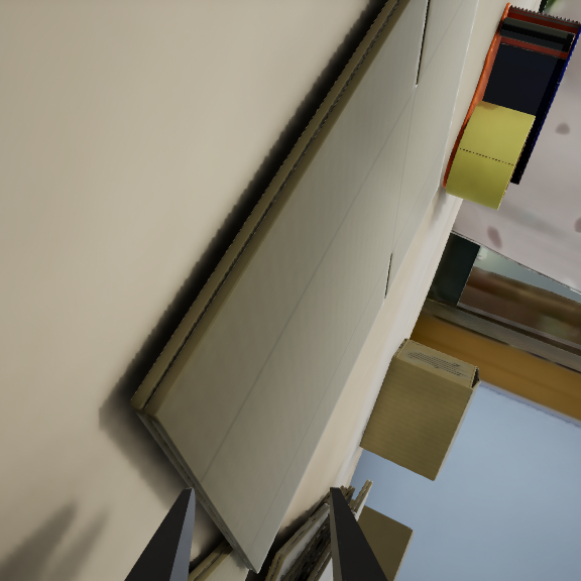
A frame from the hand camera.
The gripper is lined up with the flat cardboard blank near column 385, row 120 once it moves 39 millimeters right and 46 millimeters up.
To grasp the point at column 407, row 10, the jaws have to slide right.
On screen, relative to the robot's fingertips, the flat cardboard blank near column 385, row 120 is higher.
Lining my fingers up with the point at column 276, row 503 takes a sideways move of 1 millimeter right.
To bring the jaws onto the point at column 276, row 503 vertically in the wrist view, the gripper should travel 123 millimeters down.
